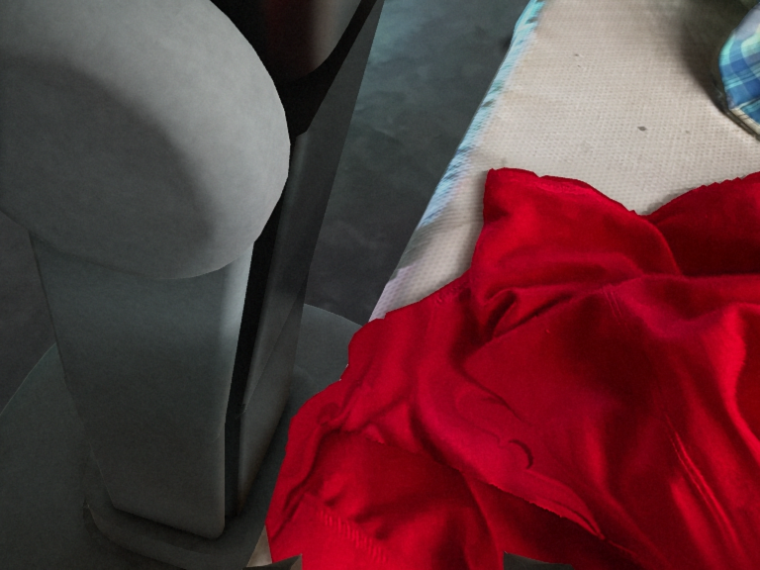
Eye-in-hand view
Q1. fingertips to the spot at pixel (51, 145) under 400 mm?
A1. yes

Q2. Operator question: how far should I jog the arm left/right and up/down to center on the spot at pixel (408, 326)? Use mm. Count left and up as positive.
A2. (-10, 70)

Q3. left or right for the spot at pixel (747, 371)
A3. right

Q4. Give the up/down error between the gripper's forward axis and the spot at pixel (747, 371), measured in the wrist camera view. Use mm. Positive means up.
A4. 48

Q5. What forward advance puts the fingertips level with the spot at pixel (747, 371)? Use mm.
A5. 121

